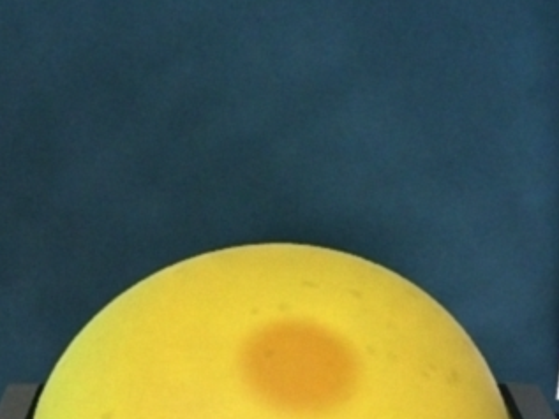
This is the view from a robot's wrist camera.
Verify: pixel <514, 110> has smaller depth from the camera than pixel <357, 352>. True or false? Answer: False
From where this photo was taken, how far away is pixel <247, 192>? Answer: About 7.9 inches
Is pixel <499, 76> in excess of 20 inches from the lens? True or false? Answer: False
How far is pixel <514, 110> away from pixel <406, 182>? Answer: About 1.0 inches
